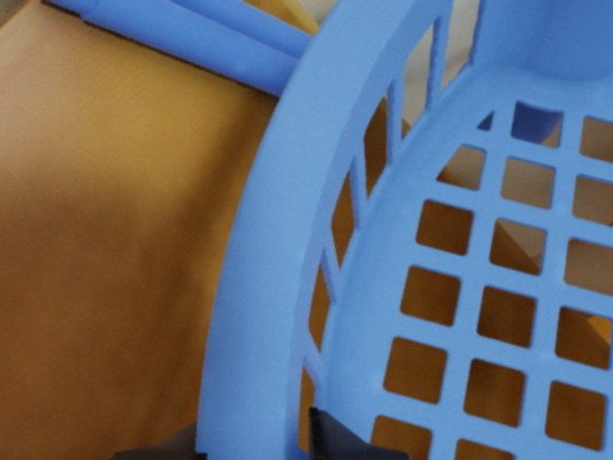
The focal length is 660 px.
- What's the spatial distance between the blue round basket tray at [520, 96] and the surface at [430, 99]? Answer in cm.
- About 3.5cm
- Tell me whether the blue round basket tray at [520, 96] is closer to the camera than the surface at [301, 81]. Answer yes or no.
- No
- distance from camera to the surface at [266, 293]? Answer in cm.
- About 10.4cm
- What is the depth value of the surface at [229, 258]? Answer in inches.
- About 4.2in
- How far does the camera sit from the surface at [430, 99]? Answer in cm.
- About 17.1cm
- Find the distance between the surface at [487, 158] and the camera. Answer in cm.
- About 18.2cm
